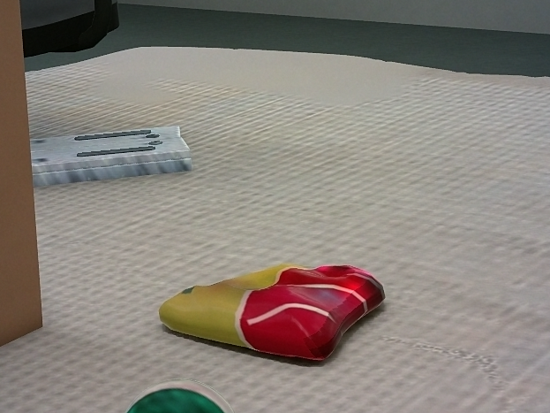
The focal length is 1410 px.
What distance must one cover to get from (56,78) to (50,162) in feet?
0.964

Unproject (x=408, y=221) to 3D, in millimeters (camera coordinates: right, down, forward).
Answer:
(66, 7, 694)

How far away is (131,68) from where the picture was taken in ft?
3.580

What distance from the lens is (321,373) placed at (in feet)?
1.723

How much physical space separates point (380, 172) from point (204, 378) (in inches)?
10.98

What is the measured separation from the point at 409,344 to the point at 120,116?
0.436 m

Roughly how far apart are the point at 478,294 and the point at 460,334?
4.4 cm

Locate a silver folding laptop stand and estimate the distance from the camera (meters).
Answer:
(109, 151), 0.801 meters

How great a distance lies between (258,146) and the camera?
2.779 ft

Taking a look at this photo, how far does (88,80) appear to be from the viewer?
1.058m

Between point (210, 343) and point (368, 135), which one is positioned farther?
point (368, 135)

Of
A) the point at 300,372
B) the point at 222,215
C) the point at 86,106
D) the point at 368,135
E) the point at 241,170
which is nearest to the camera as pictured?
the point at 300,372

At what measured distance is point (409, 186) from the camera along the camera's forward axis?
75.2 centimetres

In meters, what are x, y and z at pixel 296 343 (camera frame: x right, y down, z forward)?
(0.008, 0.052, 0.532)

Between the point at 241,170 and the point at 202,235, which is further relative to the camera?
the point at 241,170

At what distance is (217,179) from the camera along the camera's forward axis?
78.2 cm

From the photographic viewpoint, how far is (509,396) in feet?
1.634

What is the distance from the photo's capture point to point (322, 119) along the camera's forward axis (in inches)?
35.51
